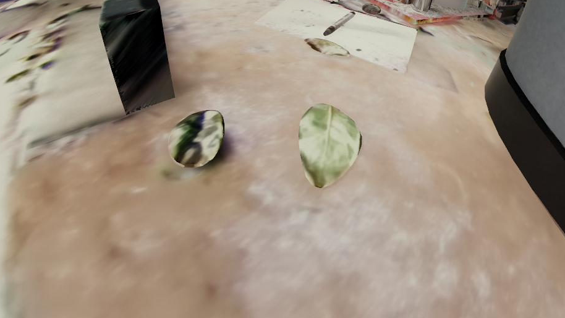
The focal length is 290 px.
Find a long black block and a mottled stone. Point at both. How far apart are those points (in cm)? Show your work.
Long black block: pixel (132, 47), depth ≈ 22.9 cm
Mottled stone: pixel (204, 143), depth ≈ 22.9 cm
Difference across the image ≈ 10.8 cm
Depth difference = 22.9 - 22.9 = 0.0 cm
Total distance = sqrt(difference across the image^2 + depth difference^2) = sqrt(10.8^2 + 0.0^2) = 10.8 cm
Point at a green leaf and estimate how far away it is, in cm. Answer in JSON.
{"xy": [326, 138], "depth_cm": 24.9}
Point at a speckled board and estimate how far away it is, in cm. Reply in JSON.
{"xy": [415, 17], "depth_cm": 48.7}
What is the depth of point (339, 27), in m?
0.426
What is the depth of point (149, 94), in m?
0.271
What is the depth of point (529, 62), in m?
0.166
